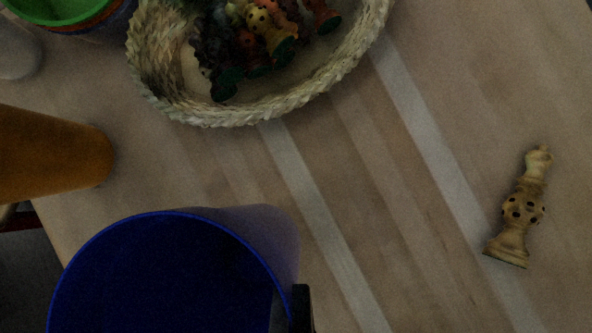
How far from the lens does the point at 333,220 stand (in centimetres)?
30.4

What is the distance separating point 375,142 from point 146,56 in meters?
0.233

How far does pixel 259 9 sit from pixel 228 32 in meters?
0.044

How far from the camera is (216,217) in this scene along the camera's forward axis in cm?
10.8

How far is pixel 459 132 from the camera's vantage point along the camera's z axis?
0.295 m

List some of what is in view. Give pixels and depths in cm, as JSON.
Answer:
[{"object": "chessman", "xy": [278, 43], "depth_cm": 25.2}]

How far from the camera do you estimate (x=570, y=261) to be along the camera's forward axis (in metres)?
0.289

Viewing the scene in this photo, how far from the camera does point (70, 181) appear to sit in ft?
0.874

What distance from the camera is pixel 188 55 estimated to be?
31.0cm

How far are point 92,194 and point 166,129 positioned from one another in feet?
0.343

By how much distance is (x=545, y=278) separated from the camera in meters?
0.291

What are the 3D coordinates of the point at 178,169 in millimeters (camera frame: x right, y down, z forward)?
(-121, 3, 314)

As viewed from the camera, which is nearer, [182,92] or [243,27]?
[243,27]

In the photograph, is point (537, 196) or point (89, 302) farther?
point (537, 196)

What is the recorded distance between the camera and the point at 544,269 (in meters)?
0.291

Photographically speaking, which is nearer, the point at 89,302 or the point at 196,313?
the point at 89,302

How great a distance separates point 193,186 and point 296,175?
10.7 cm

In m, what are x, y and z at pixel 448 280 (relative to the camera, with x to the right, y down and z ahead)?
(0.149, 0.112, 0.297)
